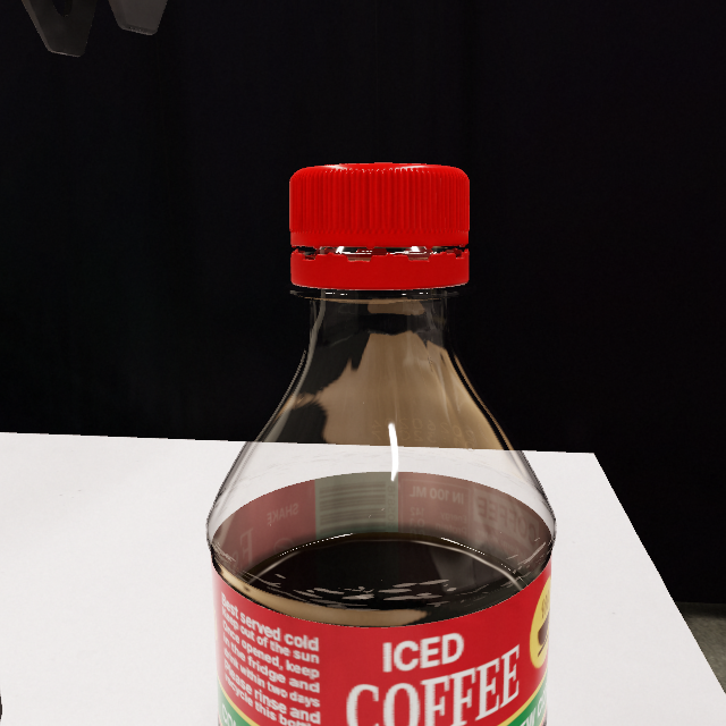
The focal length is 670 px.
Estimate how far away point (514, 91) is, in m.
1.289
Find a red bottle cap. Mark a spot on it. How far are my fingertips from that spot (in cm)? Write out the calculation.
Where the fingertips would meet: at (367, 666), depth ~ 8.2 cm
Red bottle cap: at (413, 191), depth ~ 9.9 cm
Forward = object depth - fingertip depth = 9.9 - 8.2 = 1.7 cm
Right of the fingertips ~ 0.6 cm
Down from the fingertips ~ -6.2 cm
Total distance = sqrt(forward**2 + right**2 + down**2) = sqrt(1.7**2 + 0.6**2 + (-6.2)**2) = 6.5 cm
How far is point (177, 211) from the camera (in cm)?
114.3
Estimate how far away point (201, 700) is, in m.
0.221
